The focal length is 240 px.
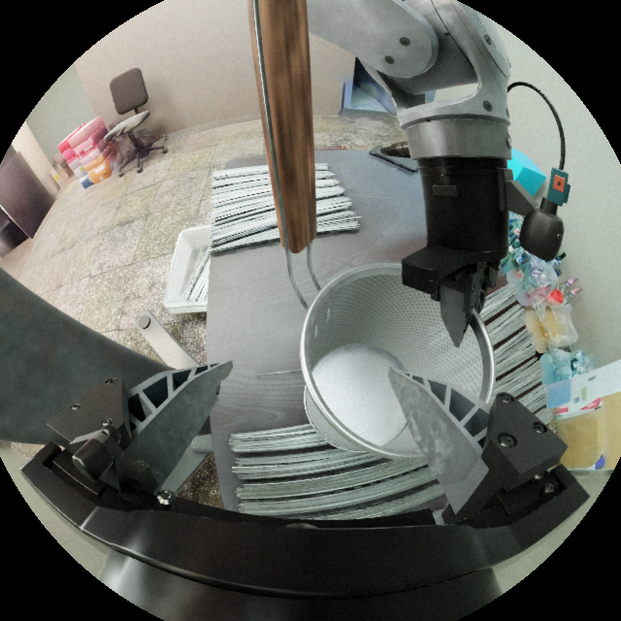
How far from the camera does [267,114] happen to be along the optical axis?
7.3 centimetres

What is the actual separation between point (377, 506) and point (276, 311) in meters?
0.368

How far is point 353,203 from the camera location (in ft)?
1.735

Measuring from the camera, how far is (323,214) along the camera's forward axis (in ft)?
1.654

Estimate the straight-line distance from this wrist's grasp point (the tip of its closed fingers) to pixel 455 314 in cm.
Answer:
12.7

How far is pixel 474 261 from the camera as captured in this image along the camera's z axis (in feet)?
0.403

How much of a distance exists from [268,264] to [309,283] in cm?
9.1

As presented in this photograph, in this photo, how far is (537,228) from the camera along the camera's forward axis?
84mm

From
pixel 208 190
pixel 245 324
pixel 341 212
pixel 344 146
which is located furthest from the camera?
pixel 208 190

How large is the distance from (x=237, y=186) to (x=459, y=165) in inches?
22.44

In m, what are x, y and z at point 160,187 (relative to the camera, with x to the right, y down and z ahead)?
(-1.108, -0.907, 1.337)

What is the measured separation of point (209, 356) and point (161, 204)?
1439 millimetres

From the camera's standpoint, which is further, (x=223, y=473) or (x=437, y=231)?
(x=223, y=473)

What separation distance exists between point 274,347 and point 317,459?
7.52 inches

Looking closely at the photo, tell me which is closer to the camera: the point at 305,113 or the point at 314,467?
the point at 305,113

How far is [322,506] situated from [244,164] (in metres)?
0.839

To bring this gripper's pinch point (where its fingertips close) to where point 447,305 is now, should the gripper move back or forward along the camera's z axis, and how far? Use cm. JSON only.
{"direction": "forward", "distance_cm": 4.8}

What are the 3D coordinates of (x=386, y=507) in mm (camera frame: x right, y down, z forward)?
(117, 303, 260)

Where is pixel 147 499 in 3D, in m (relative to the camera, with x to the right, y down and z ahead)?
(-0.031, 0.036, 0.027)

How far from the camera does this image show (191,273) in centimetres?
101.7

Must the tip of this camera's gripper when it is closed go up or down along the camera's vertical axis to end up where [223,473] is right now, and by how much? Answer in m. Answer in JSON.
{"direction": "down", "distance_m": 0.227}

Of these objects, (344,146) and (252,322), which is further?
(344,146)

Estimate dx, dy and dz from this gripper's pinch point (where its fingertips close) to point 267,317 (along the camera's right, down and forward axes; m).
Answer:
(-0.075, -0.018, 0.287)

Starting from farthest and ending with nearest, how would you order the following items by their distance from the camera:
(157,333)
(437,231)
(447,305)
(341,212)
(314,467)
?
(157,333)
(341,212)
(314,467)
(447,305)
(437,231)

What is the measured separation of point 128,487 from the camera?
0.028 meters

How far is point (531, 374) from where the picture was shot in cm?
33.9

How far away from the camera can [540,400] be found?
0.313 m
